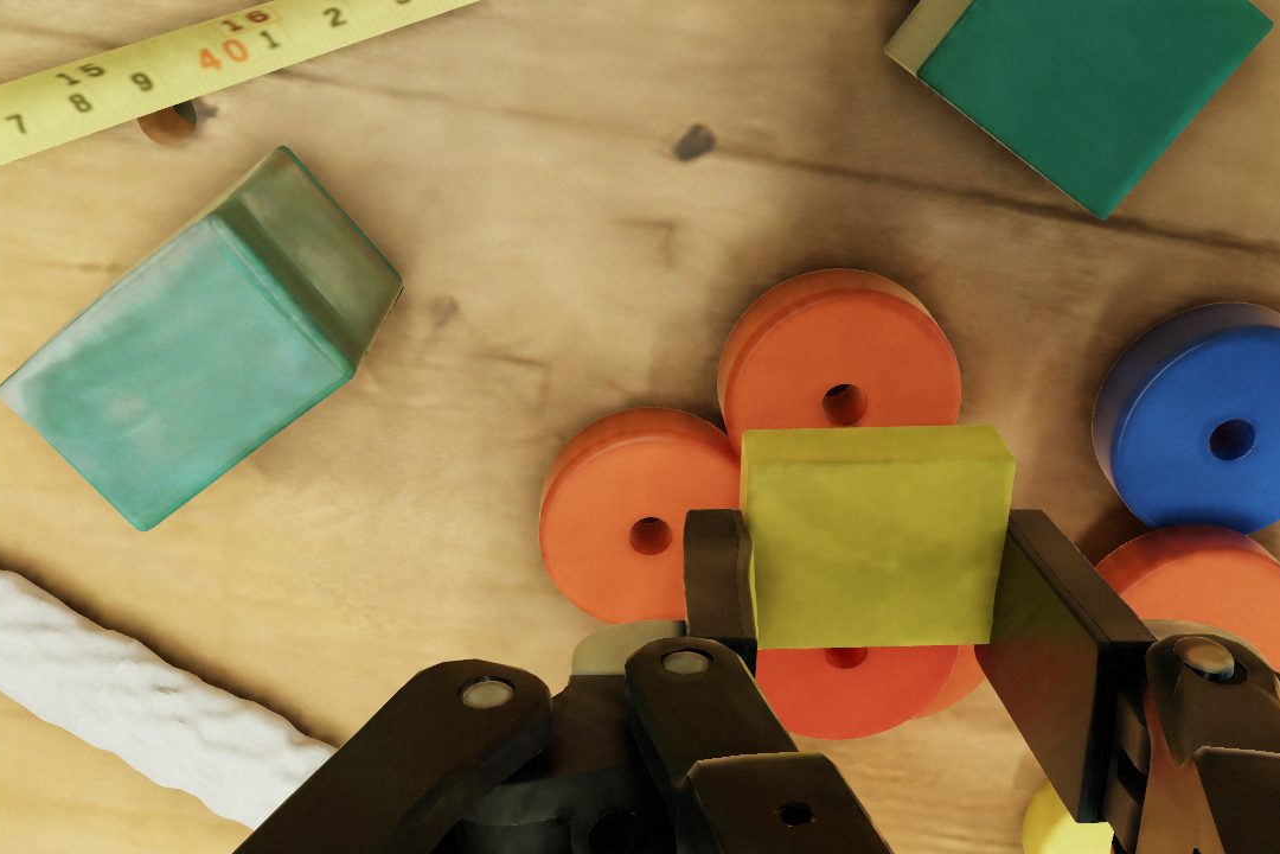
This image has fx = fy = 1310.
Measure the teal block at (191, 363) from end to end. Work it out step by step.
Physical span ≈ 5.3 cm
Endpoints: (70, 464), (358, 226)
Span in pixels = √((358 - 70)² + (464 - 226)²) = 374 px
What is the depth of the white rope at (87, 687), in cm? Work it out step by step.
Physical span ≈ 1.7 cm
Endpoints: (66, 729), (117, 632)
Span in pixels = √((117 - 66)² + (729 - 632)²) = 110 px
Depth = focal length · physical span / span in pixels = 1310 · 1.7 / 110 = 20.2 cm
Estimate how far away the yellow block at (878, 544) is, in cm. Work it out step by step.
Physical span ≈ 2.8 cm
Endpoints: (876, 427), (881, 646)
Span in pixels = √((881 - 876)² + (646 - 427)²) = 219 px
Depth = focal length · physical span / span in pixels = 1310 · 2.8 / 219 = 16.7 cm
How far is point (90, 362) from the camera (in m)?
0.167
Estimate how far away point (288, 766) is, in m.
0.225
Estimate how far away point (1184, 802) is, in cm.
10.5
